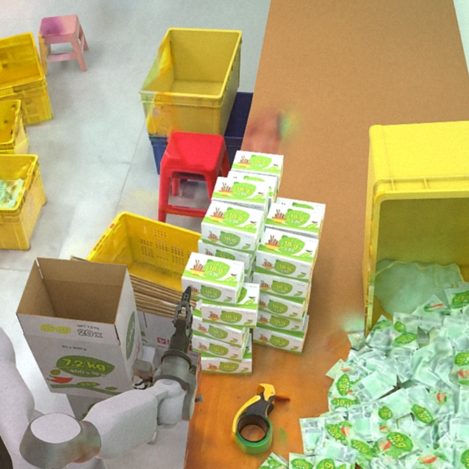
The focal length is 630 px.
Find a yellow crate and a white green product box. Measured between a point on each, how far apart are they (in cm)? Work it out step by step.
Yellow crate: at (201, 96), depth ≈ 281.9 cm
White green product box: at (216, 282), depth ≈ 156.0 cm
Difference in the image plane ≈ 70.9 cm
Depth difference = 281.9 − 156.0 = 125.9 cm
Distance = √(difference in the image plane² + depth difference²) = √(70.9² + 125.9²) = 144.5 cm
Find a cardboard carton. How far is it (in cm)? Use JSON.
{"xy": [90, 357], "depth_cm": 190.7}
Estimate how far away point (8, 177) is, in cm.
327.5
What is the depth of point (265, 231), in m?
1.660
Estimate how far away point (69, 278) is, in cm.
199.7
